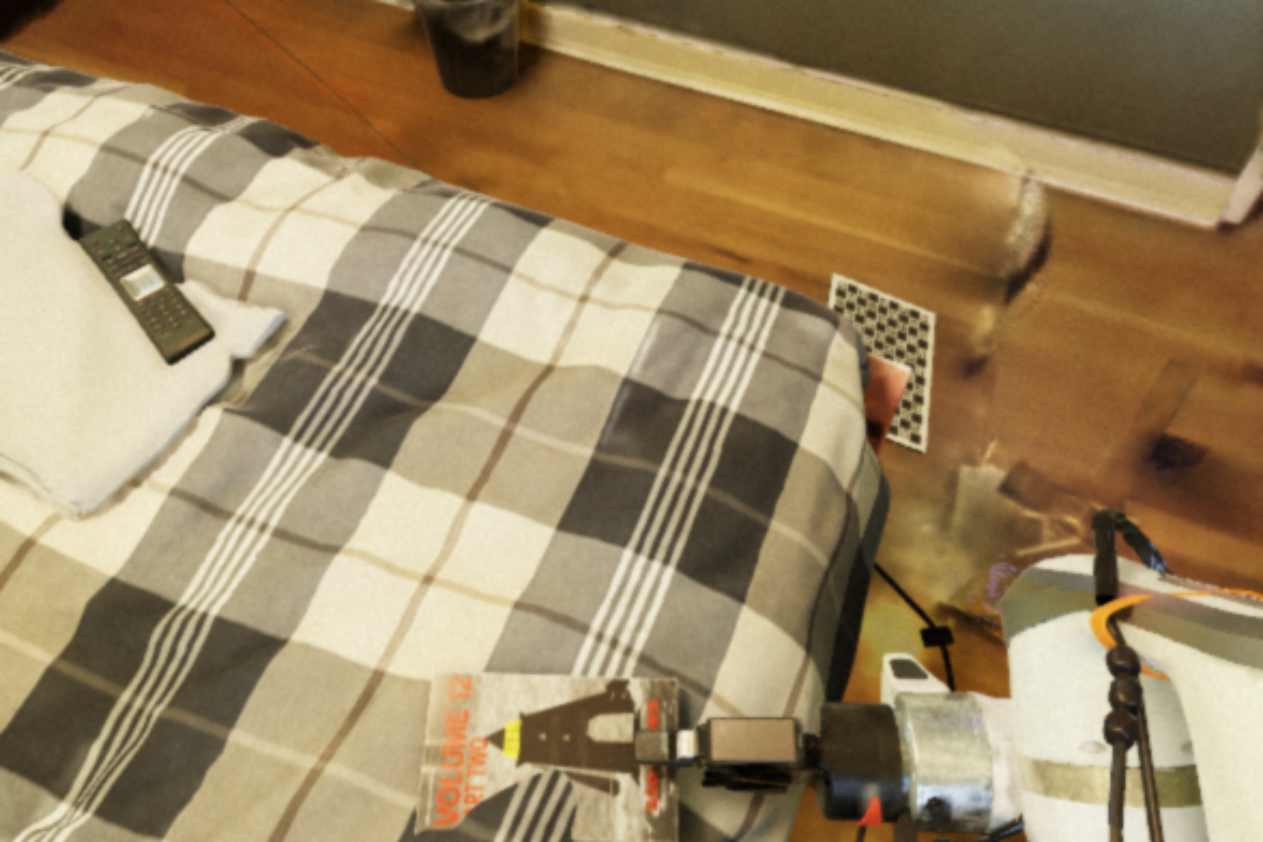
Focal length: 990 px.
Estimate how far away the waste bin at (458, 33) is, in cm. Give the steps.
Actual span ≈ 19.4 cm
Opposite edges: (421, 19), (517, 19)
Span in pixels = 517 − 421 = 96 px
Depth = focal length × actual span ÷ span in pixels = 990 × 19.4 ÷ 96 = 200.1 cm
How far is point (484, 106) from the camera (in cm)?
210.4
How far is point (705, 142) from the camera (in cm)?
201.6
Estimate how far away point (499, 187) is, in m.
1.955
